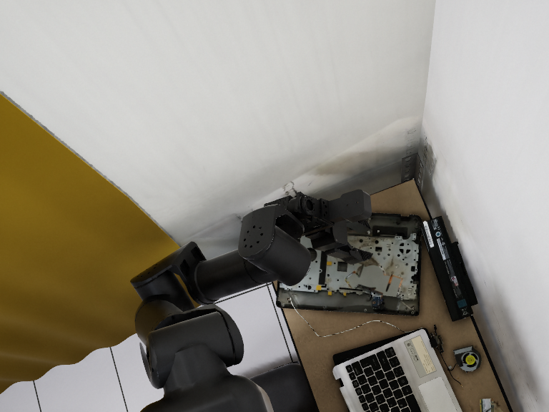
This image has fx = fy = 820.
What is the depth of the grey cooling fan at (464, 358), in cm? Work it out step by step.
True size ≈ 5.0 cm
Edge pixels: (455, 357), (481, 360)
Size in pixels = √((481 − 455)² + (360 − 357)²) = 26 px
Depth = focal length × true size / size in pixels = 820 × 5.0 / 26 = 157.7 cm
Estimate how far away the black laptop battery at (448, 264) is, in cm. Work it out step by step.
True size ≈ 20.8 cm
Edge pixels: (433, 218), (466, 317)
Size in pixels = √((466 − 433)² + (317 − 218)²) = 104 px
Depth = focal length × true size / size in pixels = 820 × 20.8 / 104 = 164.0 cm
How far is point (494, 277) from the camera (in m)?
1.406
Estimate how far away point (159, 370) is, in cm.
119.1
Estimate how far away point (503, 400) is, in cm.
158.0
